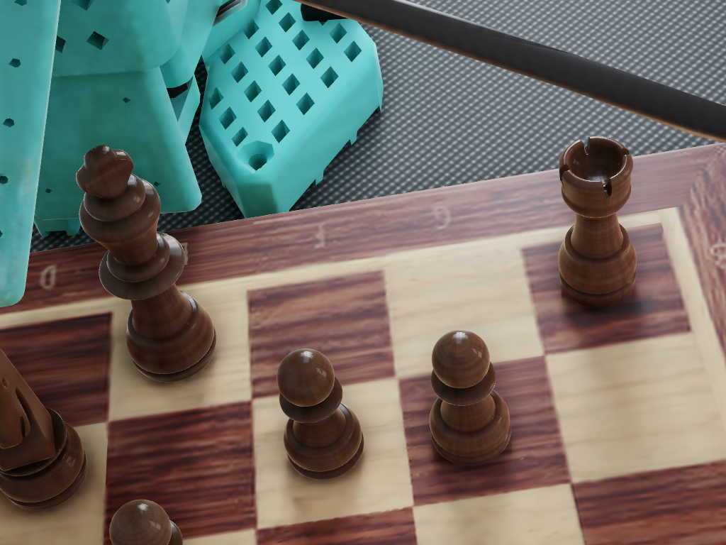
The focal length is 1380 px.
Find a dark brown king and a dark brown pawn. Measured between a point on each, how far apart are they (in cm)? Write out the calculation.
Dark brown king: at (164, 323), depth ≈ 28.2 cm
Dark brown pawn: at (470, 411), depth ≈ 26.1 cm
Offset across the image ≈ 6.3 cm
Depth offset = 28.2 − 26.1 = 2.1 cm
Total distance = √(offset across the image² + depth offset²) = √(6.3² + 2.1²) = 6.6 cm
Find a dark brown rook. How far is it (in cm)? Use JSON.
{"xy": [586, 245], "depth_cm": 27.9}
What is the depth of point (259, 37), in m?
0.372
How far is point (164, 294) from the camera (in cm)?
27.9
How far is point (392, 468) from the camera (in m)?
0.271
